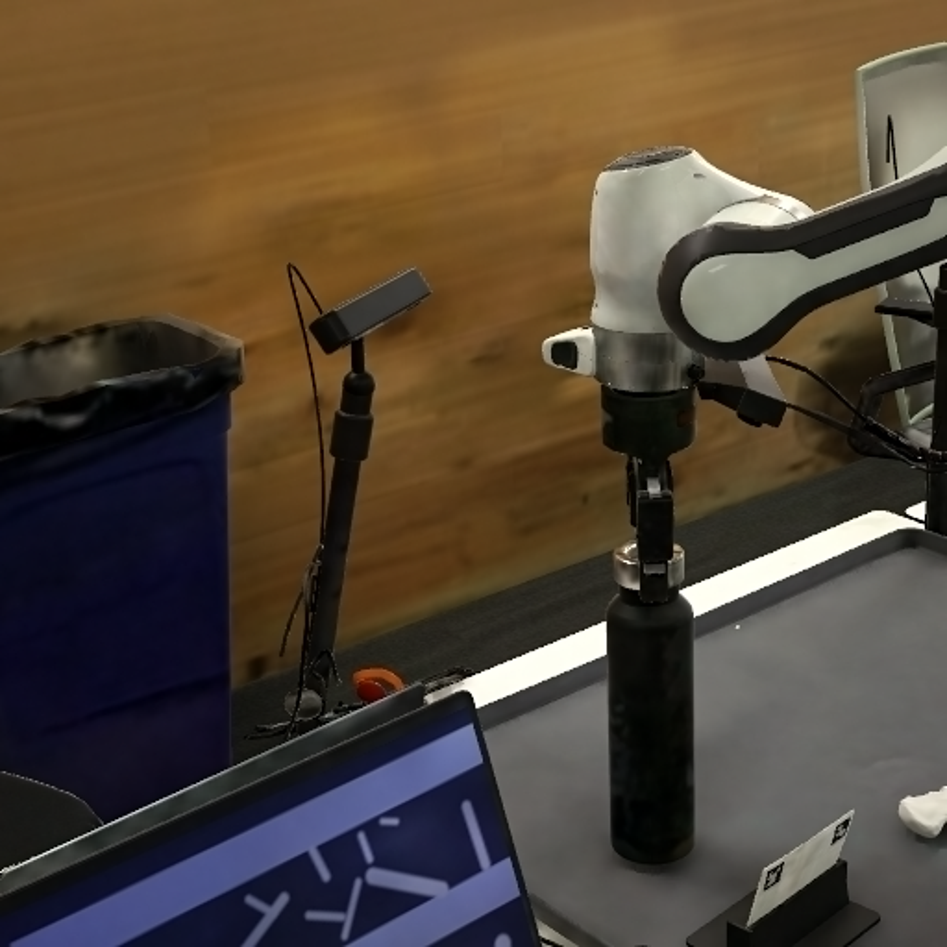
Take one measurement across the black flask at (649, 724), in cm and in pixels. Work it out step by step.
Real span: about 7.1 cm
Edge pixels: (608, 725), (695, 724)
Apparent span = sqrt((695 - 608)^2 + (725 - 724)^2) = 87 px
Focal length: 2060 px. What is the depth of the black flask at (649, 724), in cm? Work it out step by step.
Distance from the camera = focal length * real span / apparent span = 2060 * 7.1 / 87 = 168.1 cm
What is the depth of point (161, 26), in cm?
324.8
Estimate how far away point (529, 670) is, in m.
2.076
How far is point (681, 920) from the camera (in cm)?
165.5
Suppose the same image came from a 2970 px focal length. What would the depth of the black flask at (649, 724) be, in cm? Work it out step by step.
Distance from the camera = focal length * real span / apparent span = 2970 * 7.1 / 87 = 242.4 cm
